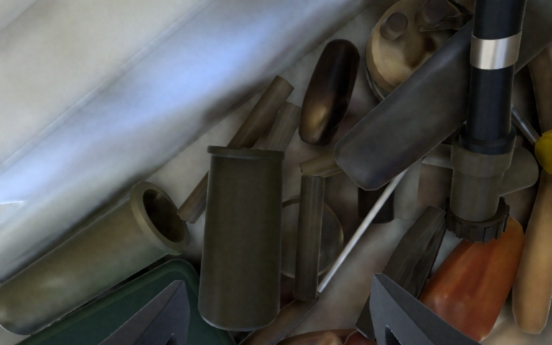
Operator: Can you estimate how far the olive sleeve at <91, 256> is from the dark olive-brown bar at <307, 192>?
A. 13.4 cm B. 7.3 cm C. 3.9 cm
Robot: A. 13.4 cm
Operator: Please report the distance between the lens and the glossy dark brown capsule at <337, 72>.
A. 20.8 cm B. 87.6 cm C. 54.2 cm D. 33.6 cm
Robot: A. 20.8 cm
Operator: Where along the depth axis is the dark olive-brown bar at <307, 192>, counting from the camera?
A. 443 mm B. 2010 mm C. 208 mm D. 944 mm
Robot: C. 208 mm
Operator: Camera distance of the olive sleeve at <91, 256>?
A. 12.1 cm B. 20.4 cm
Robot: B. 20.4 cm
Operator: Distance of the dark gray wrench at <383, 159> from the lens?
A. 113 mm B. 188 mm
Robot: B. 188 mm
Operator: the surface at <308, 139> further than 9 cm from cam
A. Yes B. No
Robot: A. Yes
